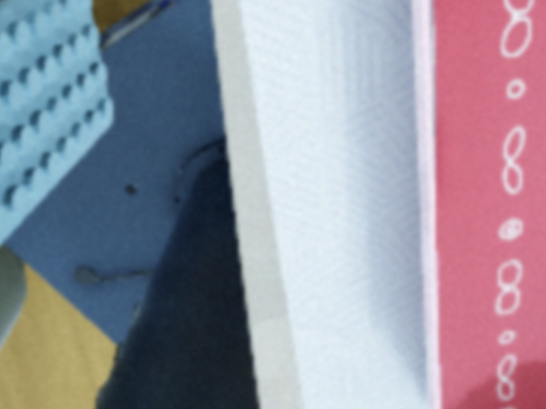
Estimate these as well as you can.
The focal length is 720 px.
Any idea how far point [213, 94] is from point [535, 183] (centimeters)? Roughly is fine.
53 cm
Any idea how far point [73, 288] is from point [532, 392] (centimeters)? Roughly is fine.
72 cm
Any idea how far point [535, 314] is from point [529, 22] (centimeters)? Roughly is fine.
15 cm
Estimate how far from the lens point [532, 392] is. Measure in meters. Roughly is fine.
0.36 m
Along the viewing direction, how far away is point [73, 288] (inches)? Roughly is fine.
38 in
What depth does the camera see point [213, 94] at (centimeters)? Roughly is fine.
78 cm
